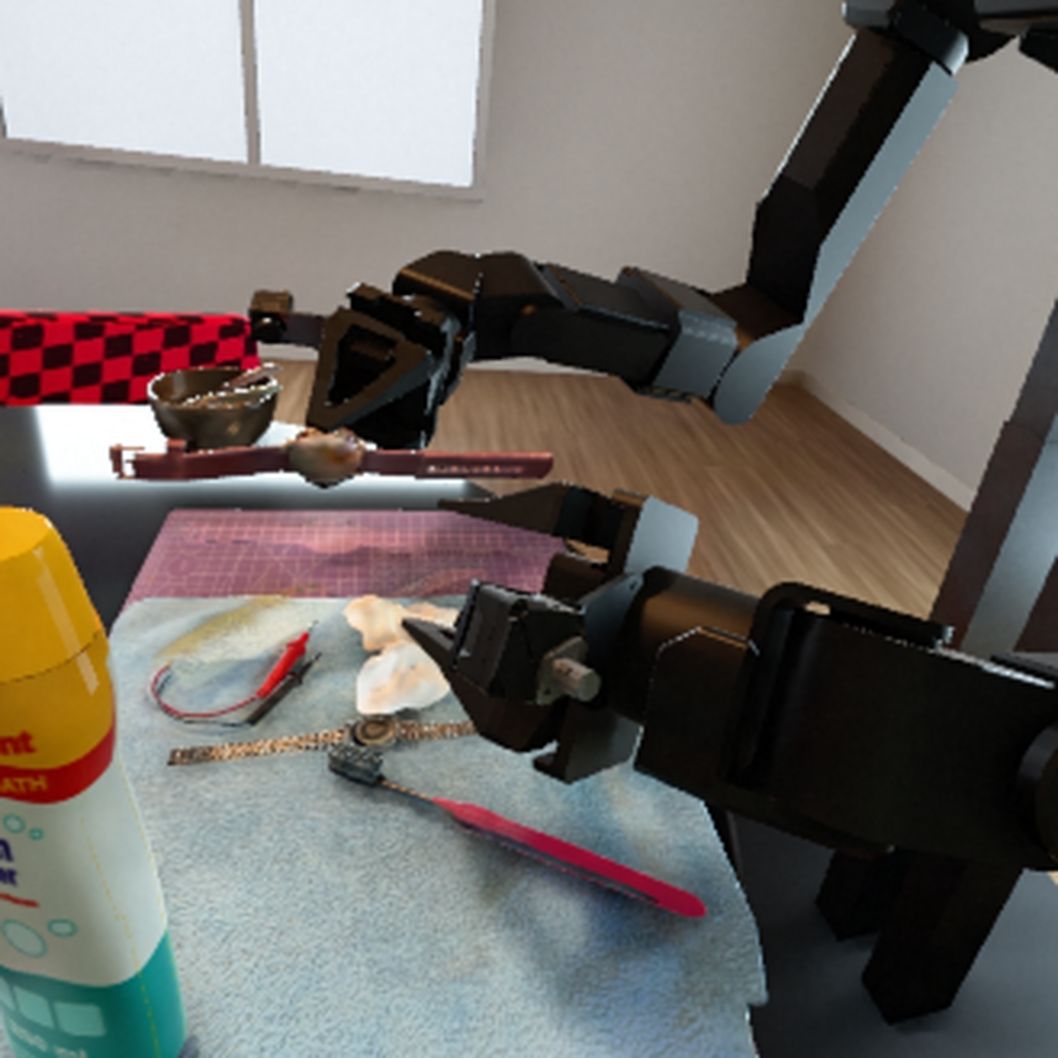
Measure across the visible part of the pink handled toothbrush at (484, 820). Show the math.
Actual size: about 18.9 cm
Edges: (328, 753), (704, 914)
Size in the image = sqrt((704 - 328)^2 + (914 - 753)^2) = 409 px
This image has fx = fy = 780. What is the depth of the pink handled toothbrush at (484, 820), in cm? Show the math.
Depth = focal length * actual size / size in the image = 780 * 18.9 / 409 = 36.0 cm
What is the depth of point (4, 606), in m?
0.18
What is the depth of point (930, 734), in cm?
22.9
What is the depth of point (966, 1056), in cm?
81.2
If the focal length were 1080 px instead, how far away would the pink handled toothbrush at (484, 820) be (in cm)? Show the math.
Depth = focal length * actual size / size in the image = 1080 * 18.9 / 409 = 49.9 cm
